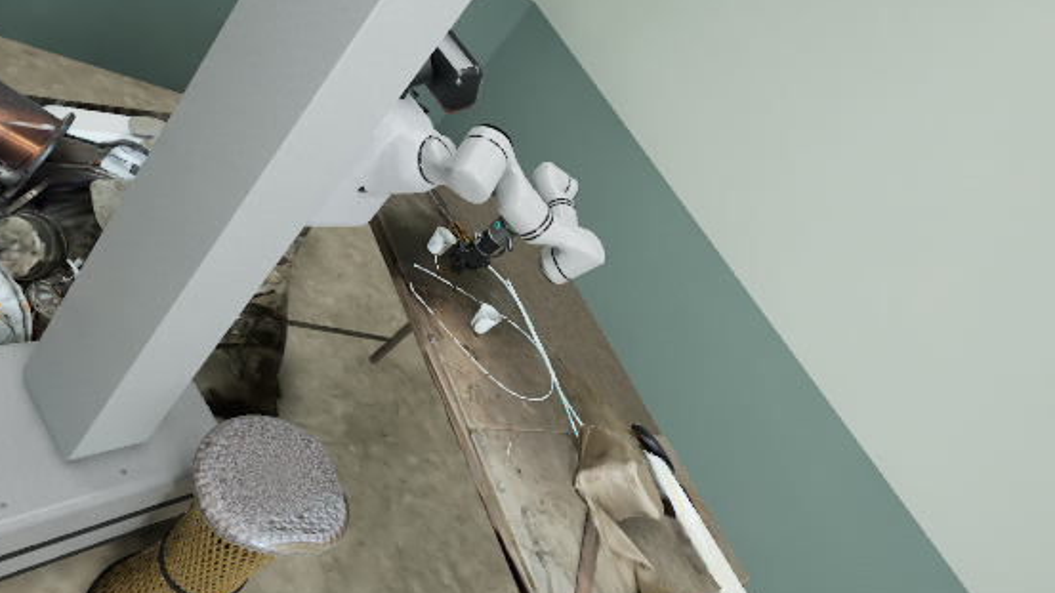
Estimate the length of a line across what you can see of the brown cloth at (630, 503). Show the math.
Real size ≈ 13.4 cm
Endpoints: (595, 523), (657, 490)
Size in the image = √((657 - 595)² + (523 - 490)²) = 70 px
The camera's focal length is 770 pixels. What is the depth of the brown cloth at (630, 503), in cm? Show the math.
Depth = focal length × real size / size in the image = 770 × 13.4 / 70 = 147.4 cm
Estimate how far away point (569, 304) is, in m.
2.071
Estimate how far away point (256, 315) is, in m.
2.207
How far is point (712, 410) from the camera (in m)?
2.383
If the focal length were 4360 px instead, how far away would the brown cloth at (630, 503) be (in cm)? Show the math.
Depth = focal length × real size / size in the image = 4360 × 13.4 / 70 = 834.6 cm
